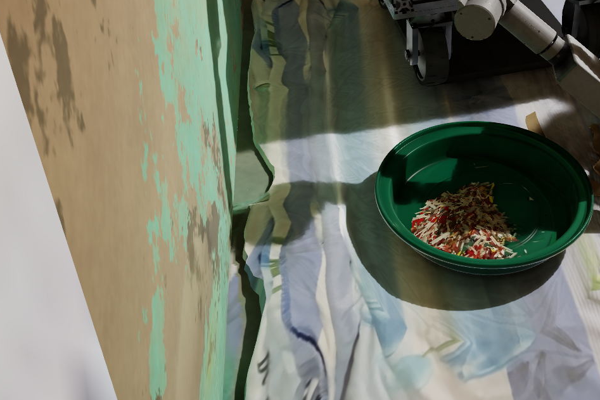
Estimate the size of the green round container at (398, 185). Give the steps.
True size: about 35.3 cm
Edges: (375, 198), (593, 198)
Size in the image = 593 - 375 = 218 px
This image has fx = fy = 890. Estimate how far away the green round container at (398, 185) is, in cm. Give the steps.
Depth = focal length * true size / size in the image = 890 * 35.3 / 218 = 144.1 cm
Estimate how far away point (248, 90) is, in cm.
190.1
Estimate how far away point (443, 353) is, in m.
1.31
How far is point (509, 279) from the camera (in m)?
1.41
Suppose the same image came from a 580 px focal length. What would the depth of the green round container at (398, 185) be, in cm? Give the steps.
Depth = focal length * true size / size in the image = 580 * 35.3 / 218 = 93.9 cm
